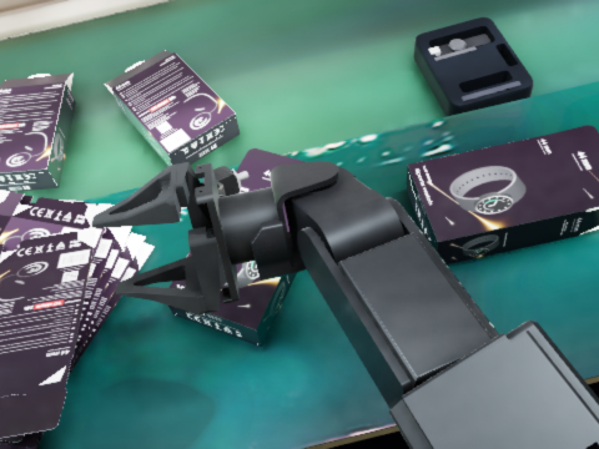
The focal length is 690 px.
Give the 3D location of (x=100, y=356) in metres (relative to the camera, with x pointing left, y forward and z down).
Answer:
(0.201, 0.689, 0.133)

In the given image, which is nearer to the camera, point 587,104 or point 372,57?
point 587,104

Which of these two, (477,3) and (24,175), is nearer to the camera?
(24,175)

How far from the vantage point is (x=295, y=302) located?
0.704 meters

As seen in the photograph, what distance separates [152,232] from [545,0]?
0.646 metres

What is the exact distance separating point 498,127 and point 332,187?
0.345m

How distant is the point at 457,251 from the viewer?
27.37 inches

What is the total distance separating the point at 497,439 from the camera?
0.387 m

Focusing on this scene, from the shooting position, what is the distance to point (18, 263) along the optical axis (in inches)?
27.53

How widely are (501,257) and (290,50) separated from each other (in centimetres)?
44.6

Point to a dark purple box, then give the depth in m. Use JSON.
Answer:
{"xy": [10, 161], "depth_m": 0.856}

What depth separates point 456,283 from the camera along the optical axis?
0.475 meters

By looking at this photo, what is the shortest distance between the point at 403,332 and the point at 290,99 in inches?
21.48

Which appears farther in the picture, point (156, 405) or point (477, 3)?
point (477, 3)

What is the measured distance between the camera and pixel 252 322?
0.649 metres

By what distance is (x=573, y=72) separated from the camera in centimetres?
90.7

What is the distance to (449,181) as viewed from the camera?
2.355ft

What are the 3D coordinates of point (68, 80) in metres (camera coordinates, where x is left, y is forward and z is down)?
(0.324, 0.955, -0.202)
